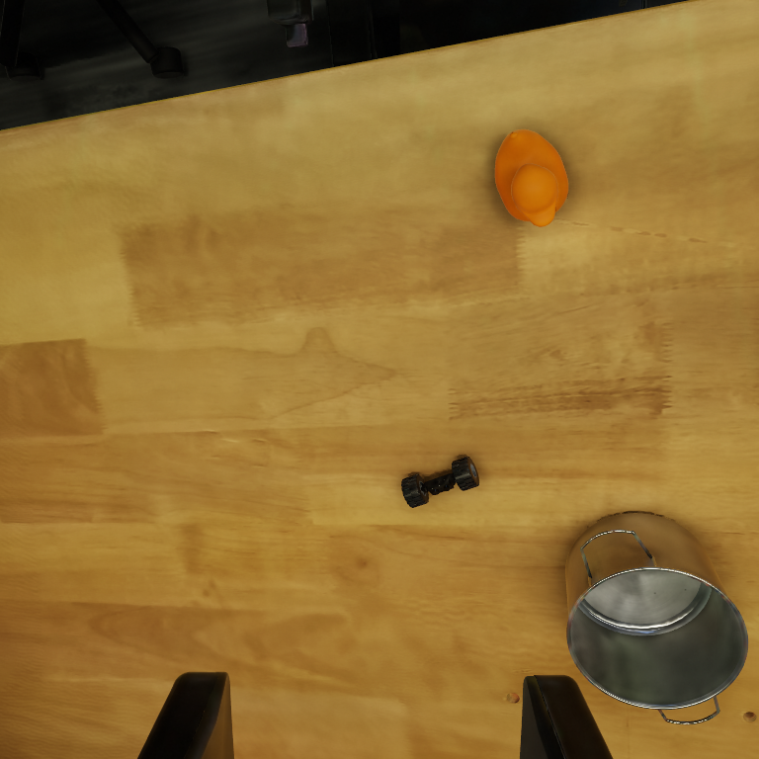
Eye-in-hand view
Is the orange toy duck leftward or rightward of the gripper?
right
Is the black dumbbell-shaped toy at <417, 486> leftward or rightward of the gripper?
right
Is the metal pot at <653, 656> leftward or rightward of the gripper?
right
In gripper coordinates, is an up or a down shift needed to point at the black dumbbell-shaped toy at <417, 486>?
down
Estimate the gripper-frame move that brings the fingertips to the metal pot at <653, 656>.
right 17.6 cm, down 18.2 cm, forward 27.1 cm
